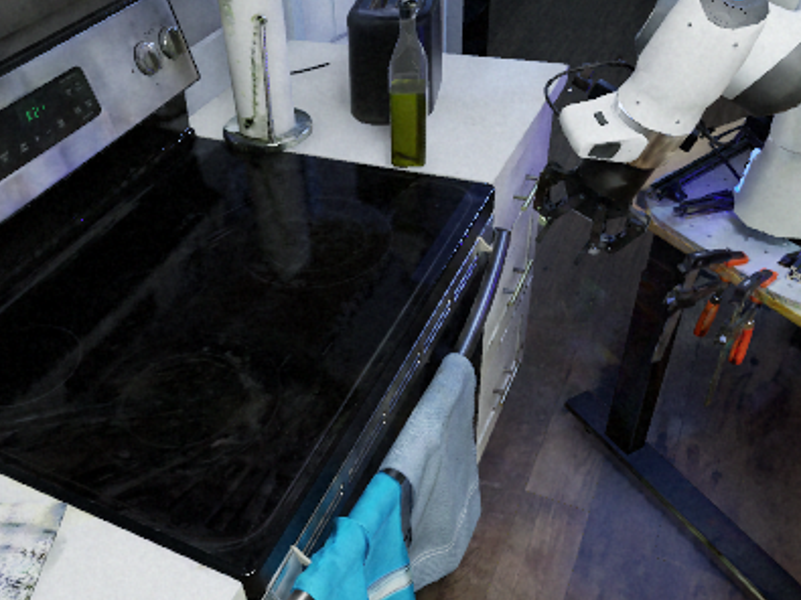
what length is the olive oil bottle at column 412, row 67
Use m.
=> around 0.230 m
I want to know how far the olive oil bottle at column 412, row 67 is from the camera. Use m.
=> around 1.130 m
Give me the width of the olive oil bottle at column 412, row 67, please. Use m.
=> around 0.059 m
What's the depth to the grey-blue cloth at column 451, row 526? Use m.
=> around 1.009 m
